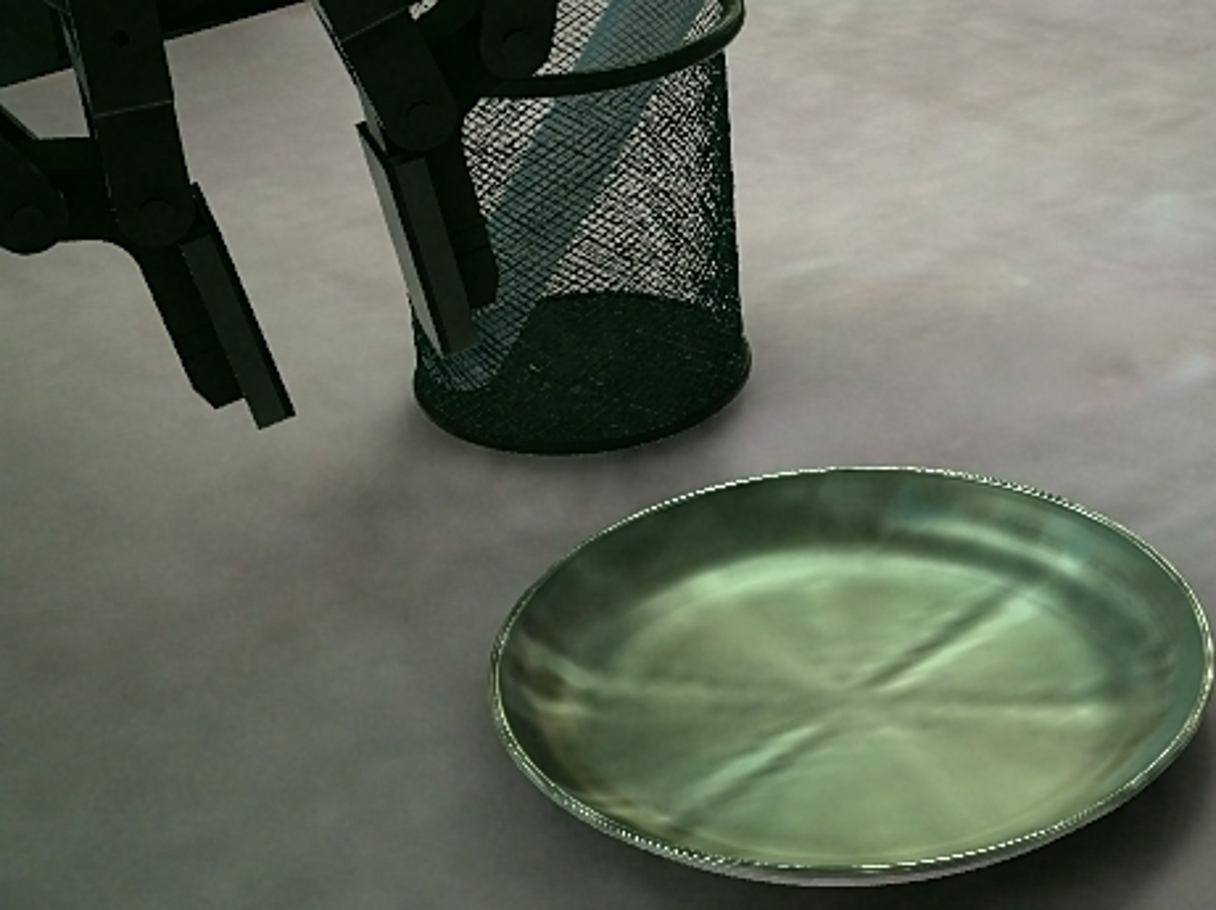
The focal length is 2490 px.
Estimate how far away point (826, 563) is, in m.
0.533
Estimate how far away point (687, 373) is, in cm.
61.2
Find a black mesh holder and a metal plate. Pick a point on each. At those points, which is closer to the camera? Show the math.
Black mesh holder: at (544, 399), depth ~ 57.8 cm
Metal plate: at (779, 618), depth ~ 51.7 cm
Depths: 51.7 < 57.8
Answer: metal plate
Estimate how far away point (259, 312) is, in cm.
66.2
